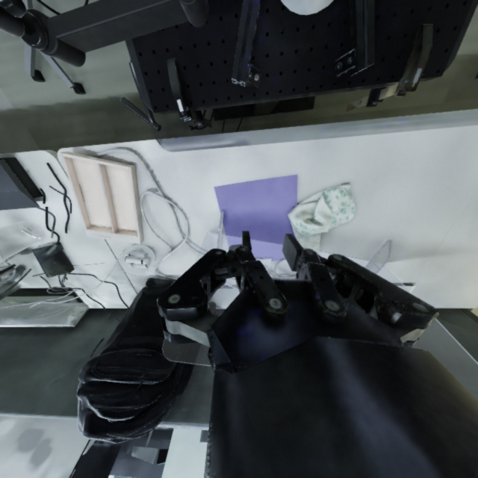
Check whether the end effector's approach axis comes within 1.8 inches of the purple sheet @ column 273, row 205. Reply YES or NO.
NO
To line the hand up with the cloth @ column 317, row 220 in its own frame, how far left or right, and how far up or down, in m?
0.219 meters to the right, 0.091 meters down
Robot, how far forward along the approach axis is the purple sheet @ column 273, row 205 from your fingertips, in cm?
around 37.9 centimeters
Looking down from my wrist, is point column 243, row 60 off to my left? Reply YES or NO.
YES
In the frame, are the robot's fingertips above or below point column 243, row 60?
below
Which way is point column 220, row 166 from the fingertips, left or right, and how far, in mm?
82 millimeters to the left
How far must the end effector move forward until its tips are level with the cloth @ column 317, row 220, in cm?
around 32.7 centimeters
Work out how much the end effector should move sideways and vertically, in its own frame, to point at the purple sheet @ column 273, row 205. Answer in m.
0.089 meters to the right, 0.054 meters down
